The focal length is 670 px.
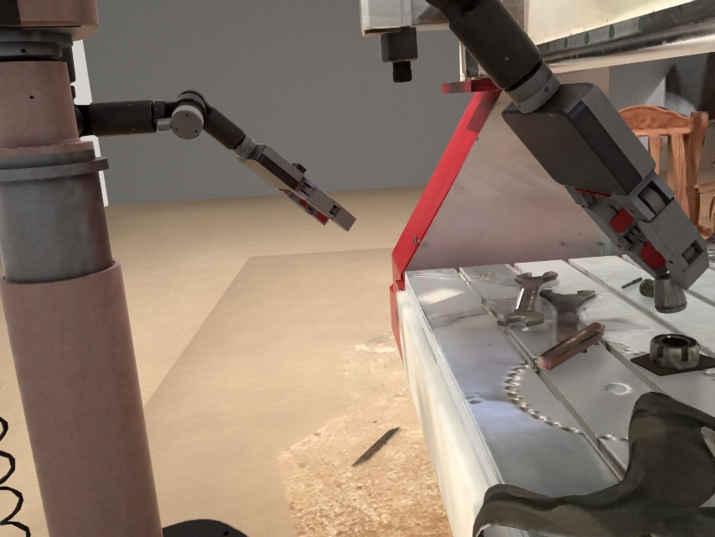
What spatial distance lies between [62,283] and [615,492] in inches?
28.12

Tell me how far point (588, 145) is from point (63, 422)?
75.0 centimetres

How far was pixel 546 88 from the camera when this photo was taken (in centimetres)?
64.1

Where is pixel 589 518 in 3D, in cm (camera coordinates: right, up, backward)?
(14.3, -15.4, -40.9)

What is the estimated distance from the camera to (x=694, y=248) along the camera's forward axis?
691 mm

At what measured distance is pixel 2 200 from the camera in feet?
2.811

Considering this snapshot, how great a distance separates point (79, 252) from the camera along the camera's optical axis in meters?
0.888

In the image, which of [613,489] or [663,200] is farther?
[663,200]

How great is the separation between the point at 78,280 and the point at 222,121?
60.3 cm

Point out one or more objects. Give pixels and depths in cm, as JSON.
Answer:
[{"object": "dark flat wrench", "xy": [565, 320], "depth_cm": 77.1}, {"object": "open-end wrench", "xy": [527, 284], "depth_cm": 91.1}, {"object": "collet nut", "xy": [676, 344], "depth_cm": 65.6}, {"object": "upright grey collet", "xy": [676, 302], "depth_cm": 73.4}, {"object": "reddish-brown bar", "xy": [562, 351], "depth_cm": 65.5}]

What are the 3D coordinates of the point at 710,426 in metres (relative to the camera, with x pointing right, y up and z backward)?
(0.245, -0.110, -0.459)

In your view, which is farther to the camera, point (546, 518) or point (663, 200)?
point (663, 200)

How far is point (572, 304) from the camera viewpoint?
2.719ft

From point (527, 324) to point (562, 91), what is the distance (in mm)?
264

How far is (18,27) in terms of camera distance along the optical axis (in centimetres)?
78.6

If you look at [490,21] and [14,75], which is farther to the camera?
[14,75]

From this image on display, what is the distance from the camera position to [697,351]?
62.4 cm

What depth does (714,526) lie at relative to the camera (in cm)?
37.0
